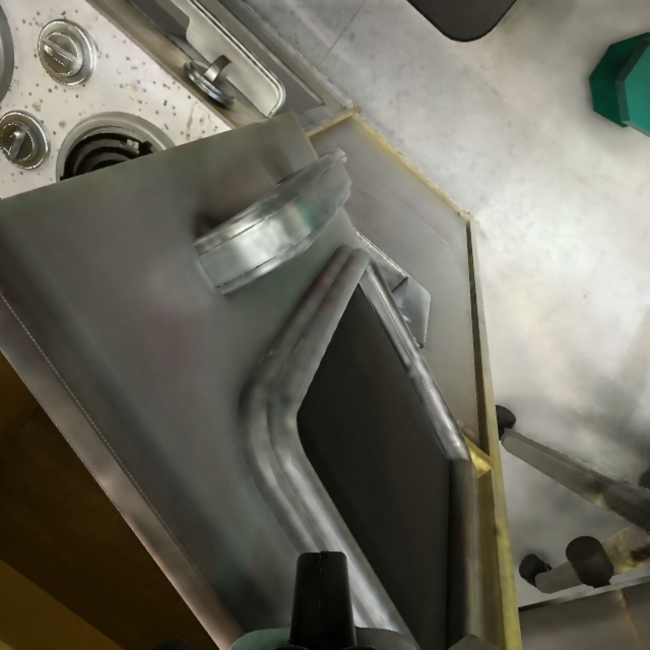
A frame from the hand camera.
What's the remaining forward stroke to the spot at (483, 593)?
About 6.0 inches, forward only.
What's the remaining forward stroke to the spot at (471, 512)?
About 5.5 inches, forward only.
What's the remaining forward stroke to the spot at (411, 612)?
About 2.4 inches, forward only.
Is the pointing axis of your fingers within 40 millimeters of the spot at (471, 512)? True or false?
false
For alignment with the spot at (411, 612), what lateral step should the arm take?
My estimate is 1.2 inches to the right.
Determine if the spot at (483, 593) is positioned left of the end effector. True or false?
false
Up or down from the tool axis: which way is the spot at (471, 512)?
You'd move down.
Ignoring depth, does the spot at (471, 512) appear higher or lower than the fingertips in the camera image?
The spot at (471, 512) is higher in the camera image.
